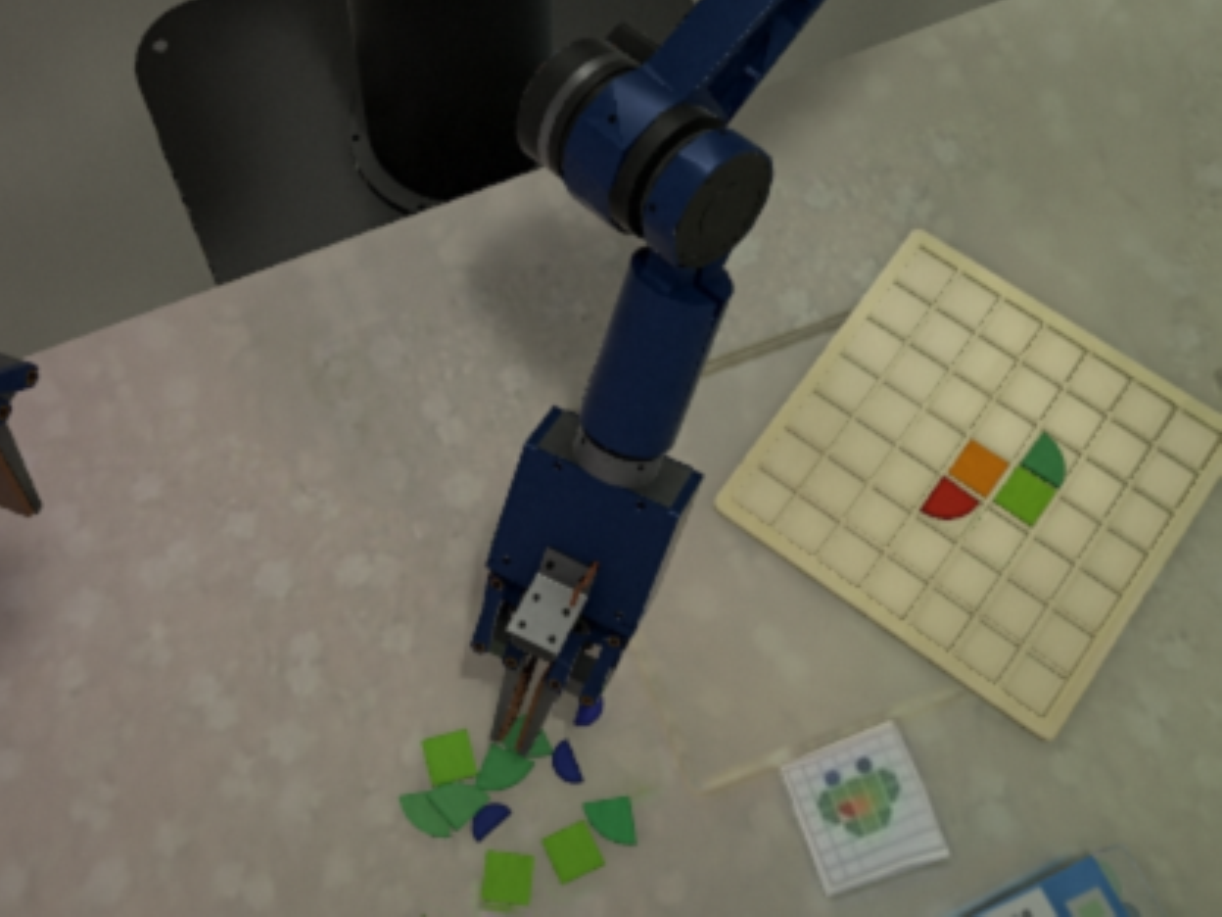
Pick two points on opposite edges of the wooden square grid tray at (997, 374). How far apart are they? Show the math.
Actual span ~ 22.3 cm
Endpoints: (817, 358), (1148, 590)
Span in pixels = sqrt((1148 - 817)**2 + (590 - 358)**2) = 404 px
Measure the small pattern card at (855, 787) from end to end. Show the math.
Actual span ~ 7.4 cm
Endpoints: (838, 740), (887, 875)
Span in pixels = sqrt((887 - 838)**2 + (875 - 740)**2) = 144 px
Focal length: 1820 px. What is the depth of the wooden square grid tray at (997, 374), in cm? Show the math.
Depth = focal length * actual span / span in pixels = 1820 * 22.3 / 404 = 100.5 cm
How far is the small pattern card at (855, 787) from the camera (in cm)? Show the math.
Depth = focal length * actual span / span in pixels = 1820 * 7.4 / 144 = 93.5 cm
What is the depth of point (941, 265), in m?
1.097
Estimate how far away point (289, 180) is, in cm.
156.0
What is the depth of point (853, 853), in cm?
96.2
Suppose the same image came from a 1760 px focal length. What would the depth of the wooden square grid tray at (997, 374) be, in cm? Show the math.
Depth = focal length * actual span / span in pixels = 1760 * 22.3 / 404 = 97.1 cm
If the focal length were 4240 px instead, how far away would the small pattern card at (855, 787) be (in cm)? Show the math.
Depth = focal length * actual span / span in pixels = 4240 * 7.4 / 144 = 217.9 cm
